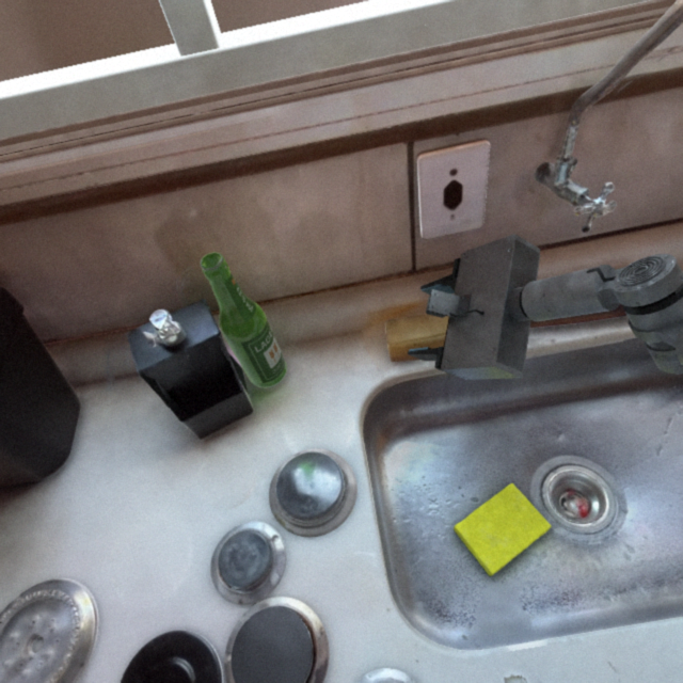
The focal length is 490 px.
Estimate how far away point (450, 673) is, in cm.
47.8
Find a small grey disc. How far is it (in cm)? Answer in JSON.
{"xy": [248, 556], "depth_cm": 55.0}
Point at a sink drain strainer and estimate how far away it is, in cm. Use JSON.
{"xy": [566, 501], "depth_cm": 72.9}
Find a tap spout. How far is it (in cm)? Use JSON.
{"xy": [635, 57], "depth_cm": 40.5}
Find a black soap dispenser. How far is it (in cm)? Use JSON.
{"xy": [161, 350], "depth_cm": 58.0}
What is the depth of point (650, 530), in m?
0.66
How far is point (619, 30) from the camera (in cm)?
46.8
